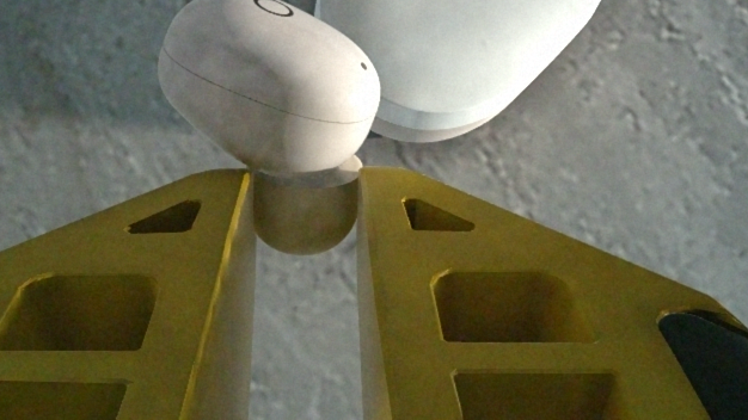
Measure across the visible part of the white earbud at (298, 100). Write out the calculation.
True size ≈ 1.6 cm
Edges: (223, 150), (366, 56)
Size in the image = √((366 − 223)² + (150 − 56)²) = 171 px
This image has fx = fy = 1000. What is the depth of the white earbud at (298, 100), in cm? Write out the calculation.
Depth = focal length × true size ÷ size in the image = 1000 × 1.6 ÷ 171 = 9.4 cm
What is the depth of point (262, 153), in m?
0.092
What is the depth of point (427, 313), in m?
0.072
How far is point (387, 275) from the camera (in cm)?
7.7
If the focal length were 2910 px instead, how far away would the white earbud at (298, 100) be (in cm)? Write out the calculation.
Depth = focal length × true size ÷ size in the image = 2910 × 1.6 ÷ 171 = 27.2 cm
